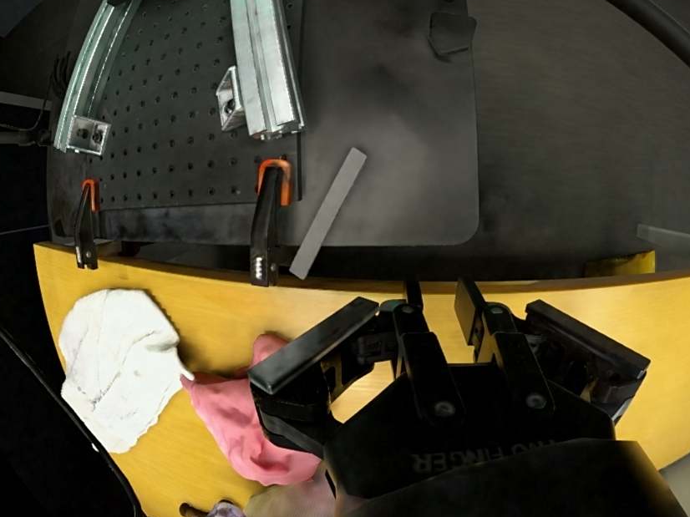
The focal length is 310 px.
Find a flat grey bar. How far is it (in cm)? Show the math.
Location: (309, 241)
Edge pixels: (295, 275), (359, 151)
Apparent span = √((359 - 295)² + (275 - 151)²) = 140 px
Physical span ≈ 12.3 cm
Distance from the camera = focal length · physical span / apparent span = 310 · 12.3 / 140 = 27.2 cm
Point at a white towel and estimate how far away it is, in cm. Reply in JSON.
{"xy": [123, 390], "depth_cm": 29.5}
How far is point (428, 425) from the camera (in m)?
0.062
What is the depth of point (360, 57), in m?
0.258
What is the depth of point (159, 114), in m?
0.253
